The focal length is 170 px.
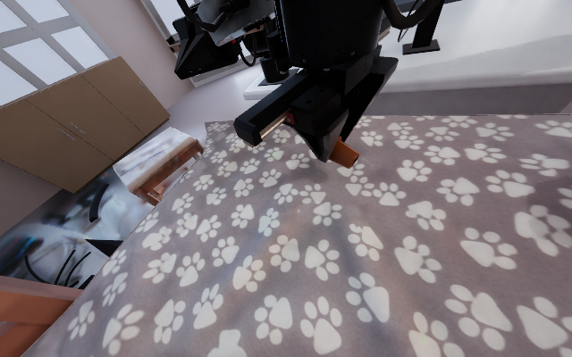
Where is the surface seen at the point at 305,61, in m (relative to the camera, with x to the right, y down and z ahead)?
(0.012, -0.071, 0.101)

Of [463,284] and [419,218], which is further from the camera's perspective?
[419,218]

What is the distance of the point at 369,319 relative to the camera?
0.120m

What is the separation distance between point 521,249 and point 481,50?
34.4cm

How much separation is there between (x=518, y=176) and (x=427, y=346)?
175 mm

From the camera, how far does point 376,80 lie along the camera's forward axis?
129 mm

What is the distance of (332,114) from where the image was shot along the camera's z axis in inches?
4.21

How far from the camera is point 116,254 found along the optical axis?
20.9 centimetres

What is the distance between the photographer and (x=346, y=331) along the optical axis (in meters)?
0.121

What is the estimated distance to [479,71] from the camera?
24.7cm

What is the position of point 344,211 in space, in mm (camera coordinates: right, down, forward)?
(61, 35, 176)

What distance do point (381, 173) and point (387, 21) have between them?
140 mm

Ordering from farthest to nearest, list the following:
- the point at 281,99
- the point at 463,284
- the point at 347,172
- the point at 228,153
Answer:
1. the point at 228,153
2. the point at 347,172
3. the point at 463,284
4. the point at 281,99

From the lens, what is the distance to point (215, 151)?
0.999ft

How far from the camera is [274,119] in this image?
100mm

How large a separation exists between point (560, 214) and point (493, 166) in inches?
2.19

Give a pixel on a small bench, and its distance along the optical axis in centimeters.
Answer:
[155, 159], 92.6 centimeters

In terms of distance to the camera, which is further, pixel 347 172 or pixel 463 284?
pixel 347 172
